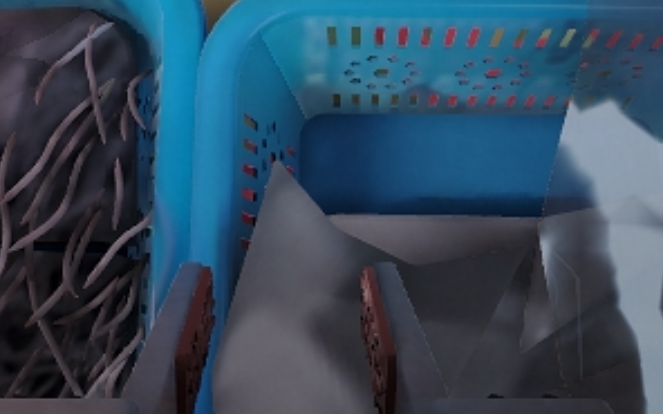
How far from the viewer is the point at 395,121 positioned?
0.888ft

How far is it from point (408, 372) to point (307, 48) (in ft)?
0.45

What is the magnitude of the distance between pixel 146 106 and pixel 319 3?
0.08 m

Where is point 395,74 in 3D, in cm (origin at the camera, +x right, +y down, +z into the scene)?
(2.4, -5.1, 24.7)

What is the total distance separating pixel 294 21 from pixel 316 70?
1.17 inches

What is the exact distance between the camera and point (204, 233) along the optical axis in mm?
202

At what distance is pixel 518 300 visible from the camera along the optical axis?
23.0cm

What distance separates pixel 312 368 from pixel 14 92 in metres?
0.12

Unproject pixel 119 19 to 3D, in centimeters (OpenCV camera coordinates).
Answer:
(-7.9, -7.0, 23.6)

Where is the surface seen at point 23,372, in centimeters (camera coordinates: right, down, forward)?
(-9.2, 4.9, 20.1)

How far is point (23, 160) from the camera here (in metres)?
0.20

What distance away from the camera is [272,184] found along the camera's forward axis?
21.4cm

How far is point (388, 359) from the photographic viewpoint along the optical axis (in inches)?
5.09

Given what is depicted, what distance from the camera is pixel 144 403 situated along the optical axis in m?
0.11

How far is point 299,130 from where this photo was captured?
0.27 metres

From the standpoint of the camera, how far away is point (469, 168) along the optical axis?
0.889 feet
